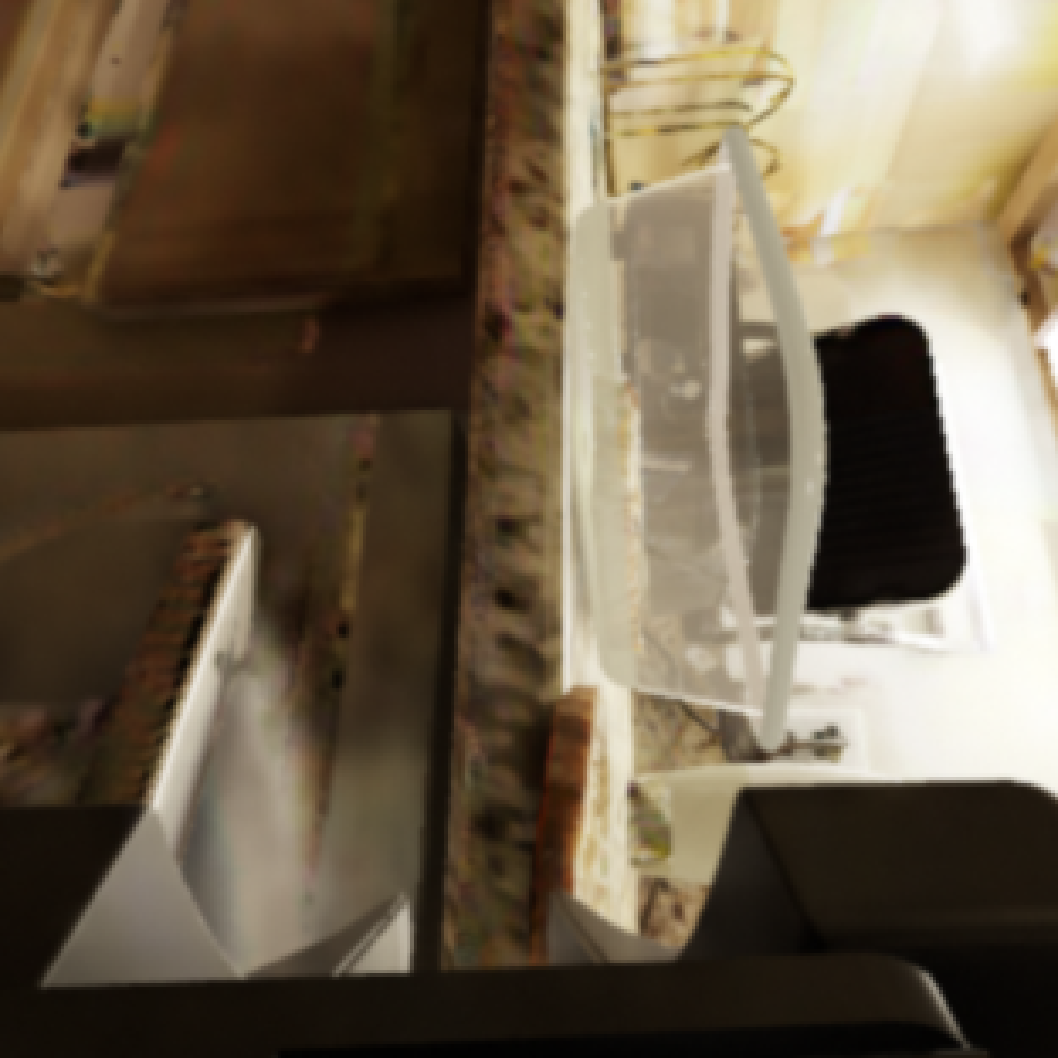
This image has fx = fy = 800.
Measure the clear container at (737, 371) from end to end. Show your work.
Actual size ~ 17.1 cm
Endpoints: (696, 172), (696, 701)
Apparent size = 701 - 172 = 529 px
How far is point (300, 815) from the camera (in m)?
0.227
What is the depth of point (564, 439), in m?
0.242
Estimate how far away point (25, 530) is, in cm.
27.5
